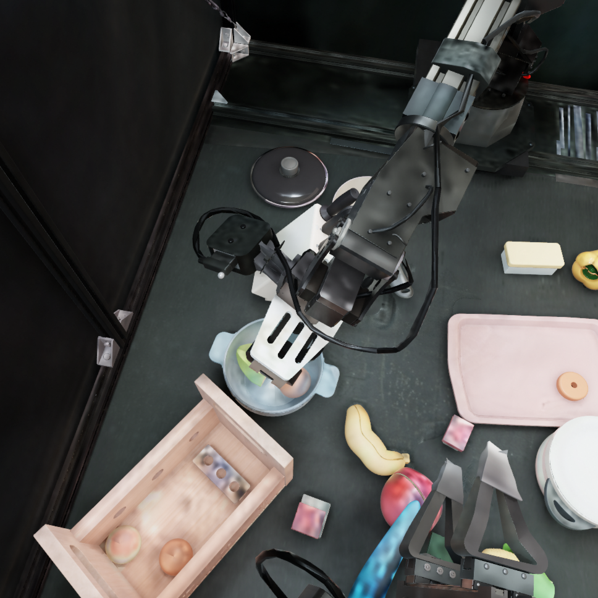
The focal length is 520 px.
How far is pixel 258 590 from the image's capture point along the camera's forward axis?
55.0cm

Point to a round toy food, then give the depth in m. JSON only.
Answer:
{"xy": [120, 548], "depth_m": 0.543}

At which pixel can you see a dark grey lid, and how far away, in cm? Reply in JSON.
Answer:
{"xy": [298, 185], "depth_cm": 78.4}

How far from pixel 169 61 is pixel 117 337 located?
38.2cm

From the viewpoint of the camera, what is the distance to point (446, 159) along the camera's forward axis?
38.2cm

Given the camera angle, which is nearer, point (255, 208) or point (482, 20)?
point (482, 20)

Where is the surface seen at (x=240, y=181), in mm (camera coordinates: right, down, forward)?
(-92, -184, 807)

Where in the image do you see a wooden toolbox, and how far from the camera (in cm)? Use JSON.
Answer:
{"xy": [174, 498], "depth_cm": 58.0}

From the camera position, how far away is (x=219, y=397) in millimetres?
512

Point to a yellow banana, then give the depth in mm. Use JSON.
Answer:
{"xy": [375, 451], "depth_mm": 588}

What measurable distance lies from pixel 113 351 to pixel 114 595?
26.9cm

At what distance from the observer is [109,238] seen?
61.3 centimetres

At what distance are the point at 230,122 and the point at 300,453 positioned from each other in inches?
21.88

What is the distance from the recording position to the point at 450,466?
16.77 inches

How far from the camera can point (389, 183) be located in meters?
0.37

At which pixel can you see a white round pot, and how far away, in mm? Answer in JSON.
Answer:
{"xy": [558, 507], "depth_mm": 556}

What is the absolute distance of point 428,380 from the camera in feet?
2.17

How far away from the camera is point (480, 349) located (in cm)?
68.1

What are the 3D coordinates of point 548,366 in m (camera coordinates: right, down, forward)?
(0.326, 0.088, 0.672)

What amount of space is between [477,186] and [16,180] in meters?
0.66

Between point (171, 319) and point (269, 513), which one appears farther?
point (171, 319)

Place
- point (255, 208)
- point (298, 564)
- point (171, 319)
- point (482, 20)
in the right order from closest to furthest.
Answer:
point (298, 564) < point (482, 20) < point (171, 319) < point (255, 208)
